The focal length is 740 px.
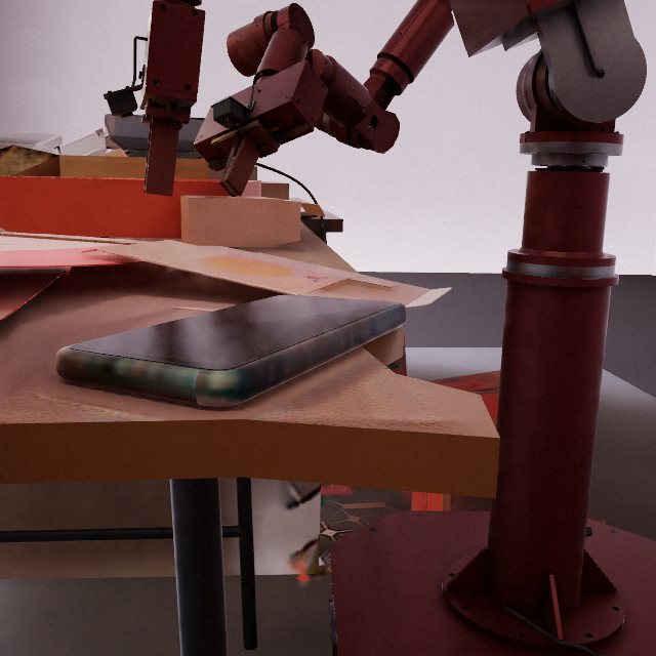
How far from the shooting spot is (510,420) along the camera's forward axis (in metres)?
0.975

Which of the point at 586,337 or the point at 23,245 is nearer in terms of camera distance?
the point at 23,245

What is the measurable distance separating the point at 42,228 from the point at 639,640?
0.896 meters

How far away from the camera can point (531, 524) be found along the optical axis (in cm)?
97.4

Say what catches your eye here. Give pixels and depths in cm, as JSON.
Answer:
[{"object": "black phone", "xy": [274, 356], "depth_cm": 24.7}]

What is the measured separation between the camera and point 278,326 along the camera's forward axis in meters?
0.295

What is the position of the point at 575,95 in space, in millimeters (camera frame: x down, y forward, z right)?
(-266, 852, 284)

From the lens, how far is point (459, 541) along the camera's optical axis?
1220mm

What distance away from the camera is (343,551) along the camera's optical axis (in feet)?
3.857

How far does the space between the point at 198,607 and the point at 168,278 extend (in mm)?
221

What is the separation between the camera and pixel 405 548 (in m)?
1.191

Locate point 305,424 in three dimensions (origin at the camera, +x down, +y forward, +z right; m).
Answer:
(0.028, 0.215, -0.006)

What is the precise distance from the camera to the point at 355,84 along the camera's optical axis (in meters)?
1.056

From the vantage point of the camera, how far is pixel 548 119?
0.919m

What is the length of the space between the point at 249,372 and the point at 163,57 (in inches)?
18.07

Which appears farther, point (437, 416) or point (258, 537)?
point (258, 537)

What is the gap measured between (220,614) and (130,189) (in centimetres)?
53.3

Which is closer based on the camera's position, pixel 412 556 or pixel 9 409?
pixel 9 409
